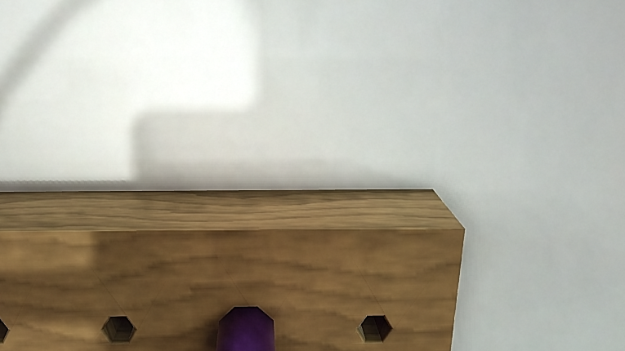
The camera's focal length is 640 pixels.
Pixel (x=67, y=213) appears at a camera distance of 13 cm.
From where the picture was taken, pixel (x=144, y=202) is about 13 cm away.
The vector from pixel (x=40, y=236) to pixel (x=332, y=296) has a length of 6 cm.
